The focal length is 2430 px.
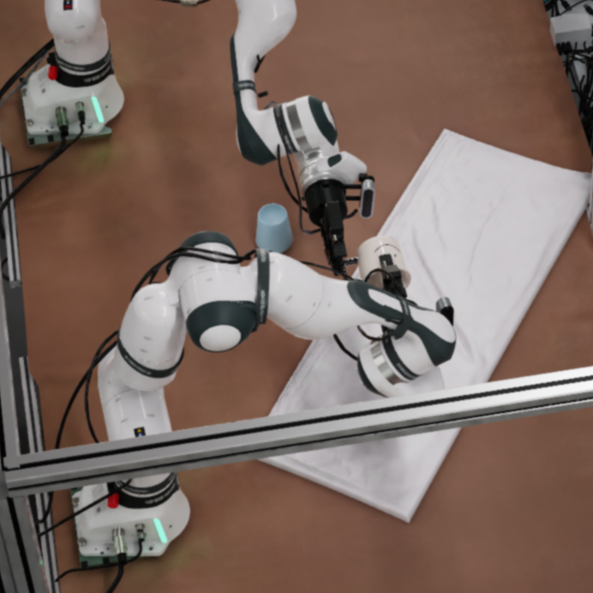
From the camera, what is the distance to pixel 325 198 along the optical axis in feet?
14.942

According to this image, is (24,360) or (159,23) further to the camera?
(159,23)

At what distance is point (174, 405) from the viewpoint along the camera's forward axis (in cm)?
465.9

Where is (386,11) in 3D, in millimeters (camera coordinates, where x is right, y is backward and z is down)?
(197, -5291, -621)

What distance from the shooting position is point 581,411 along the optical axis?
4613mm

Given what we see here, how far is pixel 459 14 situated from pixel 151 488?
148.2 centimetres

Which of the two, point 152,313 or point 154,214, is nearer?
point 152,313

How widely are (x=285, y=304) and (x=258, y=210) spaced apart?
0.983 meters

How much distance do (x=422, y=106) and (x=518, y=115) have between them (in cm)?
20.3

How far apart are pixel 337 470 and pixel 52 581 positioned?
566mm

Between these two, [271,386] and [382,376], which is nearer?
[382,376]

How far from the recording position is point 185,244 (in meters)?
4.032

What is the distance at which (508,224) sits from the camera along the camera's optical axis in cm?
488.9

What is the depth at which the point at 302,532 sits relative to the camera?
4470 mm

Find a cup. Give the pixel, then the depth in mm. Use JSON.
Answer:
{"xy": [268, 237], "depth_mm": 4849}

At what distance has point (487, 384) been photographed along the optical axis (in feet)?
10.562

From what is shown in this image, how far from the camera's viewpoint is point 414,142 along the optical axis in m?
5.052

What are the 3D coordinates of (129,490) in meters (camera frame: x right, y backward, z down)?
(-0.298, -4.336, 0.347)
